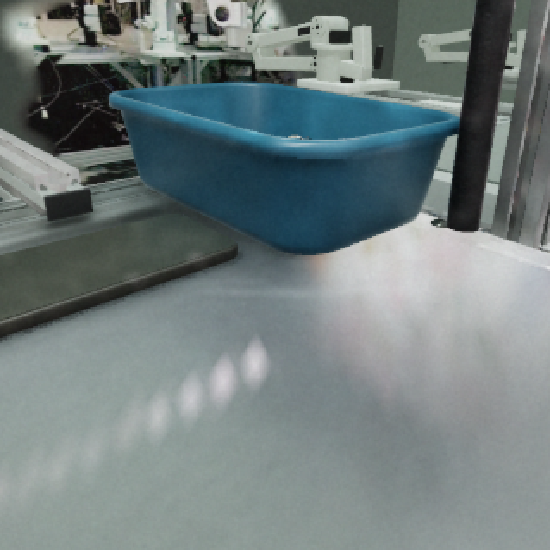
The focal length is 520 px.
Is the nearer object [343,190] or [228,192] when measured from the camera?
[343,190]

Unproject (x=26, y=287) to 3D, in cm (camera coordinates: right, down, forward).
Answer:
(-11.7, 0.4, 25.5)

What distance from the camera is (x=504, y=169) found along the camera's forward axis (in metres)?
0.321

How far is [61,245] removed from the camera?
11.74 inches

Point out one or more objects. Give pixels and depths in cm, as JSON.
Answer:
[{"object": "blue tub", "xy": [245, 166], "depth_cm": 29.3}, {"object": "dark phone", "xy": [149, 250], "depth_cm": 29.2}]

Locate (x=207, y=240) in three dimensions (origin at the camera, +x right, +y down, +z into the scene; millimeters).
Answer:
(-38, -22, 306)

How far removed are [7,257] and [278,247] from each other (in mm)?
145

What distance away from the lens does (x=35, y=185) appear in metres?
0.356

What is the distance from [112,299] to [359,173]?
143 mm

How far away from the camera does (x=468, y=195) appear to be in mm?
317

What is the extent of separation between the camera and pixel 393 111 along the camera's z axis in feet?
1.230

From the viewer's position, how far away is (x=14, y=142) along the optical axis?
17.42 inches

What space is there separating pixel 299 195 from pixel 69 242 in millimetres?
134

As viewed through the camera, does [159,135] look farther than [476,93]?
Yes

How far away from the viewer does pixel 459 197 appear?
320mm

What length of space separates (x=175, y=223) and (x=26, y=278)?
0.096m

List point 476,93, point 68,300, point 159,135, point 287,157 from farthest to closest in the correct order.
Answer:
point 159,135 → point 476,93 → point 287,157 → point 68,300

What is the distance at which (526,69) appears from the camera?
0.292m
